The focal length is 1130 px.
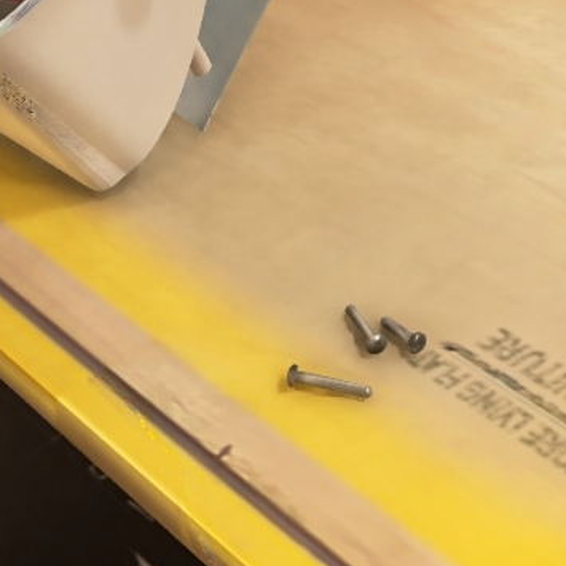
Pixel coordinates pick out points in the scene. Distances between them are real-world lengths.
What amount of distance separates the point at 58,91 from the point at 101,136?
0.03 meters

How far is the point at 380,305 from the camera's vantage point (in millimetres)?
377

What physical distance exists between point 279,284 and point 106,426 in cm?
8.3

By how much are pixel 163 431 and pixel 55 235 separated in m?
0.11

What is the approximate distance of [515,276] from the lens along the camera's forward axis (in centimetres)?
38.7

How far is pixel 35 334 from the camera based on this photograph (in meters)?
0.37

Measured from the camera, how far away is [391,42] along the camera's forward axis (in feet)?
1.69

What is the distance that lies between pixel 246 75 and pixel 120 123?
0.358 ft

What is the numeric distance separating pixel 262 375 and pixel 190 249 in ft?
0.23

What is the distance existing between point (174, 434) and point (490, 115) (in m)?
0.21

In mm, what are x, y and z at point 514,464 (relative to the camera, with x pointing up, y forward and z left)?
(-52, 322, -66)

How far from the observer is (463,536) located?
0.994 ft

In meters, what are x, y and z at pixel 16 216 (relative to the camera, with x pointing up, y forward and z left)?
(0.025, 0.421, 0.099)

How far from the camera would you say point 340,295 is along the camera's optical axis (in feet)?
1.25

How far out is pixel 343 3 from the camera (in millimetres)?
547

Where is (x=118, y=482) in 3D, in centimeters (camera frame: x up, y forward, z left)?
(-6.0, 34.1, 5.0)

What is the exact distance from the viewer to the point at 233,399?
1.132 ft

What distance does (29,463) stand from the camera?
3.263ft
